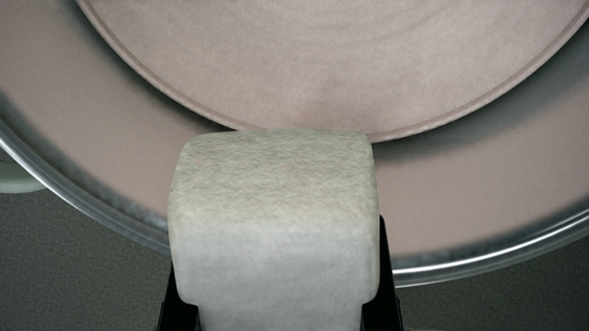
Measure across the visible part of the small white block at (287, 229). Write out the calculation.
True size ≈ 3.4 cm
Edges: (167, 229), (379, 229)
Size in pixels = 379 - 167 = 212 px
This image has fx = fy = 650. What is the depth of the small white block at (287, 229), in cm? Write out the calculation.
Distance = focal length · true size / size in pixels = 650 · 3.4 / 212 = 10.4 cm
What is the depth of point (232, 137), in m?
0.117
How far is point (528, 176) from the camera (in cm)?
23.1
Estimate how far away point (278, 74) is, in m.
0.269
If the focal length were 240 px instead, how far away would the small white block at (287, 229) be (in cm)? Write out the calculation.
Distance = focal length · true size / size in pixels = 240 · 3.4 / 212 = 3.8 cm
